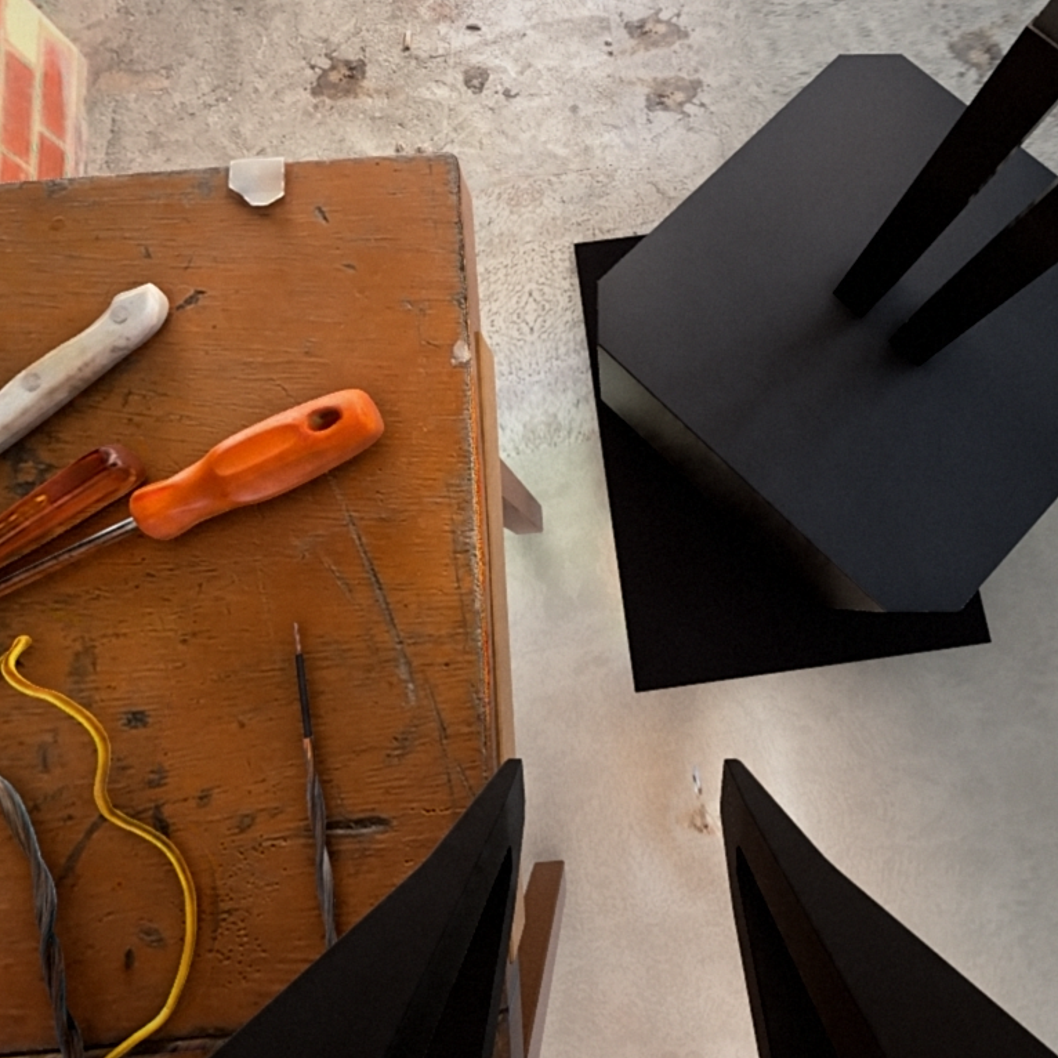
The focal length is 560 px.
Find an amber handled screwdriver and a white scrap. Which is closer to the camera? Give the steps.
Amber handled screwdriver: at (11, 542), depth: about 21.1 cm
White scrap: at (268, 185), depth: about 24.6 cm
Compare the depths: 21.1 < 24.6
Closer to the camera: amber handled screwdriver
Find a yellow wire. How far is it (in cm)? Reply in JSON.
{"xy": [188, 949], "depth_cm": 19.8}
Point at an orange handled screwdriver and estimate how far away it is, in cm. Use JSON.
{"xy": [294, 453], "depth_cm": 20.6}
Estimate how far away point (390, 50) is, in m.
1.108
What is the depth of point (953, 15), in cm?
111.2
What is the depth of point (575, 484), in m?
0.955
